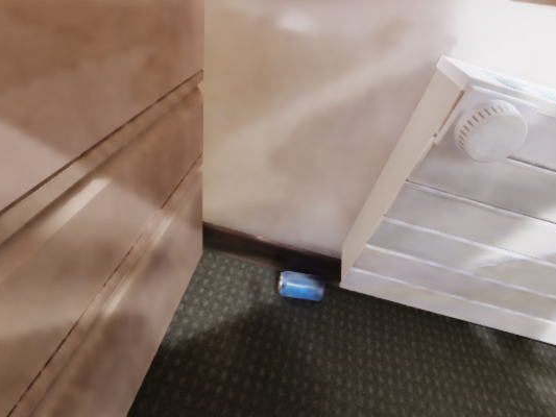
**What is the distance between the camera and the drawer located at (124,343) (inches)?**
It's roughly 13.9in from the lens.

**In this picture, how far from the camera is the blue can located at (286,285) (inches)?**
26.8in, roughly.

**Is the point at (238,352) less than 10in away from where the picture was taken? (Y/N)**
N

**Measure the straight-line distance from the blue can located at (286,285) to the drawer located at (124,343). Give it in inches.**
Around 15.5in, point to point.

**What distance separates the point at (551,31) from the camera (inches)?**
Somewhere near 12.9in.

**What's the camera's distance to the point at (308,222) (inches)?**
I'd say 25.3in.

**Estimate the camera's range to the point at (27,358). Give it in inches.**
Approximately 7.9in.

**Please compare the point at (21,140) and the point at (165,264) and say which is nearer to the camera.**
The point at (21,140), I think.

